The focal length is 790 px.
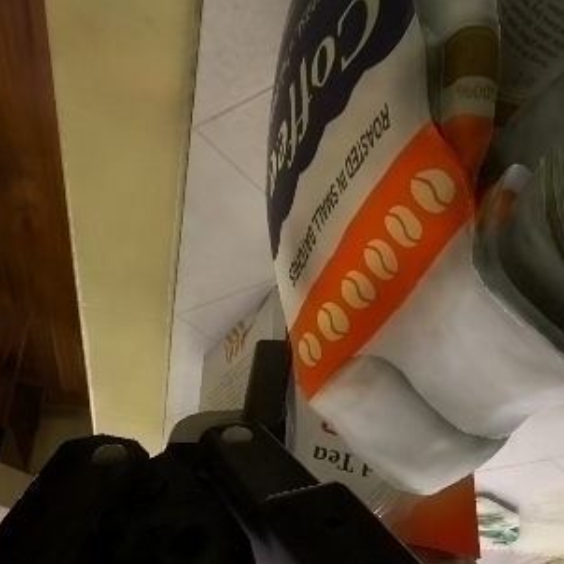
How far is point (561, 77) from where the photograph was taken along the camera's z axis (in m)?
0.19

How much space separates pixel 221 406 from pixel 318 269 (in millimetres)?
254

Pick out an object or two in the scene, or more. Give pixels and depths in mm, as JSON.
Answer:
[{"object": "coffee bag", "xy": [436, 243], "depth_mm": 162}]

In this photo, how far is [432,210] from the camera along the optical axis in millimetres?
162

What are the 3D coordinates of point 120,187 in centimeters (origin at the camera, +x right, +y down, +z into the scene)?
(-7.3, -4.2, 36.1)

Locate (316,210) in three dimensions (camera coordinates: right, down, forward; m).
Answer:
(0.009, -0.018, 0.203)

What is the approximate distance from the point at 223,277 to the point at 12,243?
1705 mm

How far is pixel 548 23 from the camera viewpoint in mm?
197

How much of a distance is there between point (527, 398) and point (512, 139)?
63mm

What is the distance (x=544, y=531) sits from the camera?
787 millimetres

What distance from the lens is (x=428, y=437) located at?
0.620 feet

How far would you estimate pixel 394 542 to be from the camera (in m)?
0.09

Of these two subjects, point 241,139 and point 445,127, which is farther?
point 241,139

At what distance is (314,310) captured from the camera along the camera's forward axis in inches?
8.29

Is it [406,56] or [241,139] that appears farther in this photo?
[241,139]

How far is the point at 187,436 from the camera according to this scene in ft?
0.42

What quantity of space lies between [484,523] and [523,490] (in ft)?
0.20
